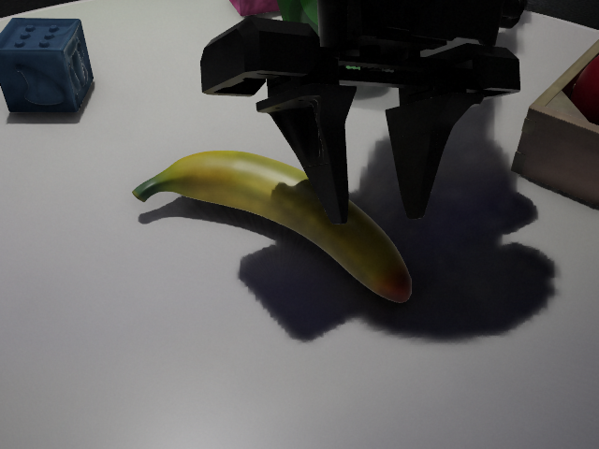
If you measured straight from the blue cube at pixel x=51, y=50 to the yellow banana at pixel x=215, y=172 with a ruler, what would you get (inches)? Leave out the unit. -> 6.8
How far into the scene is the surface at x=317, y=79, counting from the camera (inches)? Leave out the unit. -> 13.0
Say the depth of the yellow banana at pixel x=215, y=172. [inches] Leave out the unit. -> 16.1
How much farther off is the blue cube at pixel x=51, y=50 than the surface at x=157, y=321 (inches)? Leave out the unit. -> 4.7
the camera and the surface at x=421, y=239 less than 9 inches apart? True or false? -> false
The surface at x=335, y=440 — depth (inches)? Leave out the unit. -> 12.2
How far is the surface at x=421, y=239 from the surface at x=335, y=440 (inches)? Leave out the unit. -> 5.9
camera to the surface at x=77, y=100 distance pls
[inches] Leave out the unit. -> 20.4
